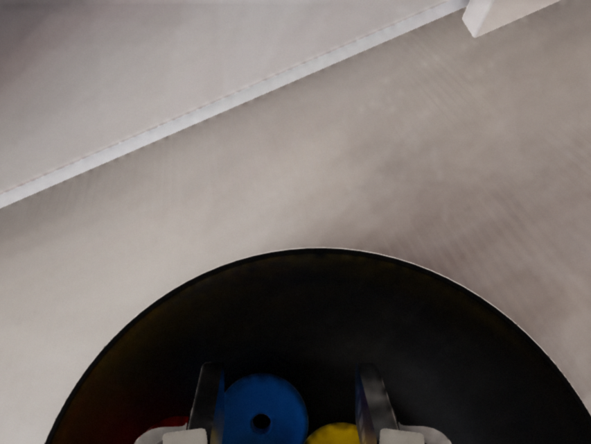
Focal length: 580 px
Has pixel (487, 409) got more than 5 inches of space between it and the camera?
yes
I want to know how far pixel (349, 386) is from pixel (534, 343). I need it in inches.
3.2 inches
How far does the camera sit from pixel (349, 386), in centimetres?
23.3 centimetres
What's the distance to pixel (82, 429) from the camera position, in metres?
0.184 metres
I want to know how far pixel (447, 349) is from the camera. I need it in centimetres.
21.1 centimetres
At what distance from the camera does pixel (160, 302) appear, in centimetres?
17.8 centimetres
